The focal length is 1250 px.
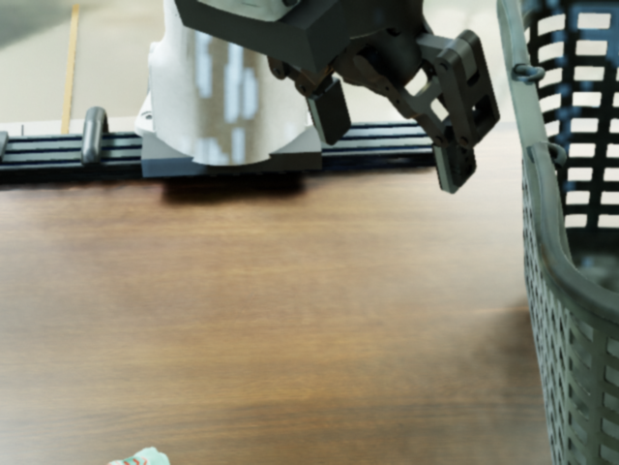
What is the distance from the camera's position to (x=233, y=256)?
112.3 cm

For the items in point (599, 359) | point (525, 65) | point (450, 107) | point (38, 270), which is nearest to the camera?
point (450, 107)

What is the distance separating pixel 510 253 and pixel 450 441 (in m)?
0.240

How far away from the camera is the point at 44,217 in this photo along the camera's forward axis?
1.175 metres

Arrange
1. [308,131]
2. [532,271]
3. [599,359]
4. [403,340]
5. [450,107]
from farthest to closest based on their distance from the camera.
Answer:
1. [308,131]
2. [403,340]
3. [532,271]
4. [599,359]
5. [450,107]

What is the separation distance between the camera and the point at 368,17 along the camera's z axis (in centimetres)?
61.4

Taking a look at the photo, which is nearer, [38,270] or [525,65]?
[525,65]

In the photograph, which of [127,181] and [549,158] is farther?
[127,181]

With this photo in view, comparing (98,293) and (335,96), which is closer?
(335,96)

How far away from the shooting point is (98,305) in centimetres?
107.1

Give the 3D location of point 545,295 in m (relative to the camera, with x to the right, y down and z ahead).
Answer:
(0.159, 0.043, 0.839)

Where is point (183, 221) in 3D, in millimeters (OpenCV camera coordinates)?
(-118, -10, 1167)

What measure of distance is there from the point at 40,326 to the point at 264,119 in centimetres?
28.6

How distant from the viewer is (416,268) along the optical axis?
1.104 metres

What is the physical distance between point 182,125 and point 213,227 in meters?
0.101

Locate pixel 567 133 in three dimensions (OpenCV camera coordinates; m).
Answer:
(0.212, -0.081, 1.023)

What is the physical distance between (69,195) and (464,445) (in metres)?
0.481

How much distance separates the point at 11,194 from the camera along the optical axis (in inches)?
47.50

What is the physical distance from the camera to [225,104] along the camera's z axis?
3.768ft

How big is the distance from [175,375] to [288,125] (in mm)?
301

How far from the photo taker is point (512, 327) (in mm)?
1039

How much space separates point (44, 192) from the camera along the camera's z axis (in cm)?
120.8

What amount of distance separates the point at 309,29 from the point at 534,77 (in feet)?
1.002
